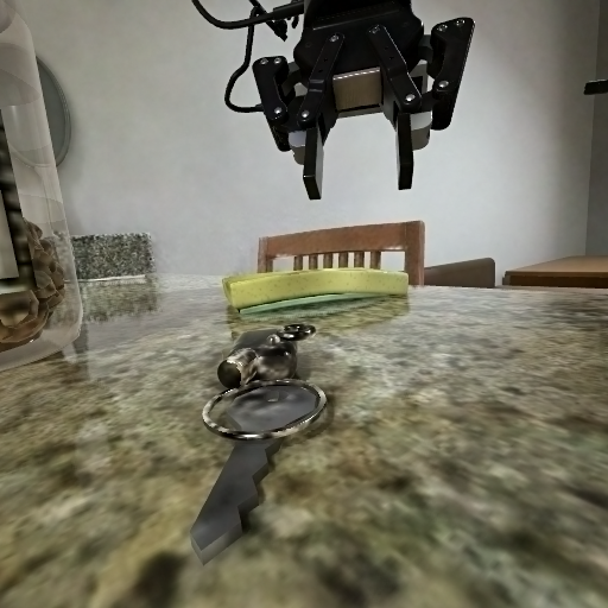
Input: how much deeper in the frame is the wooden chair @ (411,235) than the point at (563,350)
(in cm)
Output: 63.6
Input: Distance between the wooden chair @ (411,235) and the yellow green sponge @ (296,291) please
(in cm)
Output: 60.2
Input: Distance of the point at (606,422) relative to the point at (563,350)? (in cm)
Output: 4.3
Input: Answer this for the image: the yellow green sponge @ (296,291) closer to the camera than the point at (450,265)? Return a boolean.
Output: true
